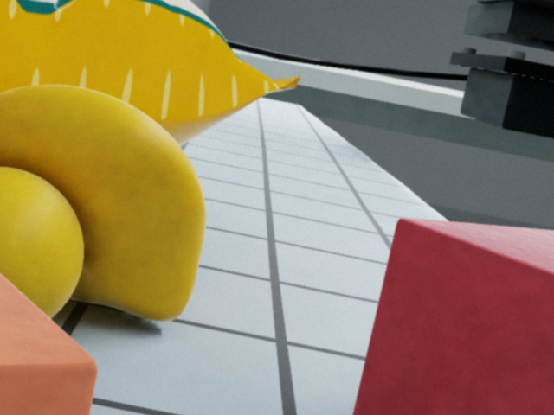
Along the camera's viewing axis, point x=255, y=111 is 30.7 inches out.
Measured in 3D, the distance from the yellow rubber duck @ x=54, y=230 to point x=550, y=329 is 3.1 inches.
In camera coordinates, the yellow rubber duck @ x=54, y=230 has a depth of 6.0 inches.
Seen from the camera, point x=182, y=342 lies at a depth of 7.1 inches.
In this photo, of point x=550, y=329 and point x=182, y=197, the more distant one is point x=182, y=197.
